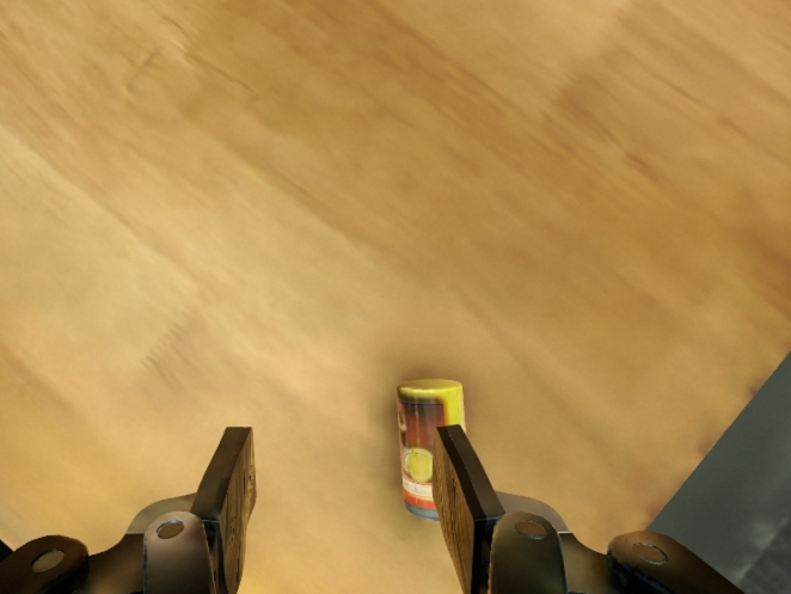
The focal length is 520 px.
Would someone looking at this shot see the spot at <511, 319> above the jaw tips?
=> Yes.
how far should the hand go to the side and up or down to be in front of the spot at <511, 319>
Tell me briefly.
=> Roughly 3.0 inches to the right and 0.4 inches up.
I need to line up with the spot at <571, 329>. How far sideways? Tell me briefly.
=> Looks like 4.0 inches to the right.
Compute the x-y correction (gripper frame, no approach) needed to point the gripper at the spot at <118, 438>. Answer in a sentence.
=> It's 3.9 inches to the left and 1.7 inches down in the gripper's frame.
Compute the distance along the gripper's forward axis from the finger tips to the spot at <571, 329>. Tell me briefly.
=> About 3.5 inches along the axis.
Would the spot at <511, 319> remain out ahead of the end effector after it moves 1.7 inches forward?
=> Yes
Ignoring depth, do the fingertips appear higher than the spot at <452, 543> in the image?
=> Yes.
